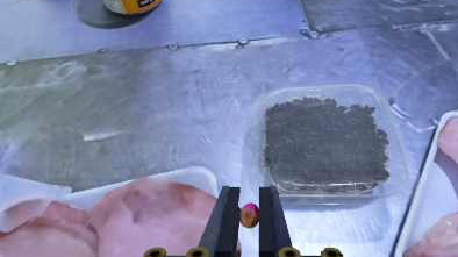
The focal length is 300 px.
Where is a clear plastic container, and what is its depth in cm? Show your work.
Position in the image: (288, 133)
Edges: (248, 151), (406, 144)
Size in pixels = √((406 − 248)² + (151 − 144)²) = 158 px
True size ≈ 14.9 cm
Depth = focal length × true size / size in pixels = 300 × 14.9 / 158 = 28.3 cm
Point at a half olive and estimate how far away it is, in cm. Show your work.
Position in the image: (251, 209)
Edges: (249, 203), (249, 228)
Size in pixels = 228 − 203 = 25 px
True size ≈ 1.7 cm
Depth = focal length × true size / size in pixels = 300 × 1.7 / 25 = 20.4 cm
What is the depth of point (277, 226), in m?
0.157
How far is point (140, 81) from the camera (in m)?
0.389
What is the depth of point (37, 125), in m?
0.354
